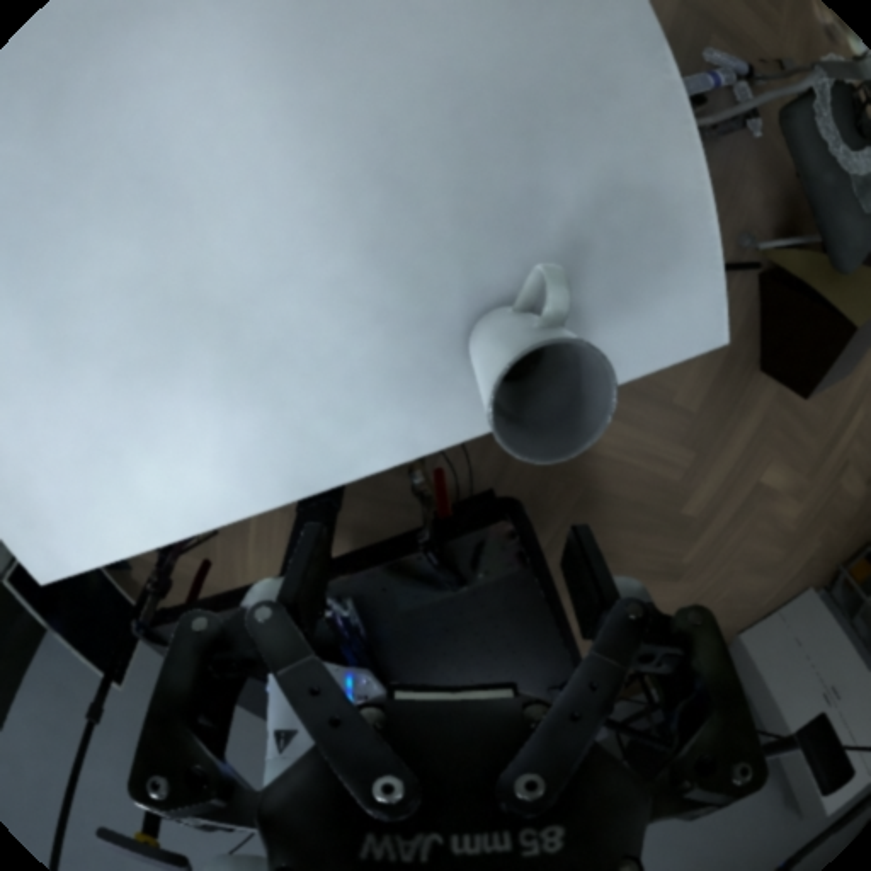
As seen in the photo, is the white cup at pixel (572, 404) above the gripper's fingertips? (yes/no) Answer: yes
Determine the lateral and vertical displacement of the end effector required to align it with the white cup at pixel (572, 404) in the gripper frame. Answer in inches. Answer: 3.8 in right, 0.5 in down
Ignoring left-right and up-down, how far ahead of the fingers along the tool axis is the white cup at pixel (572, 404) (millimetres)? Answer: 141 mm
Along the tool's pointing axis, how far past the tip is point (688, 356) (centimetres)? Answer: 24.2 cm
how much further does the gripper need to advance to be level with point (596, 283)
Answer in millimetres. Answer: 230 mm
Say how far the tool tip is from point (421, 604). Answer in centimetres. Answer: 35.4 cm
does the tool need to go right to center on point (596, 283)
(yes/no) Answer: yes
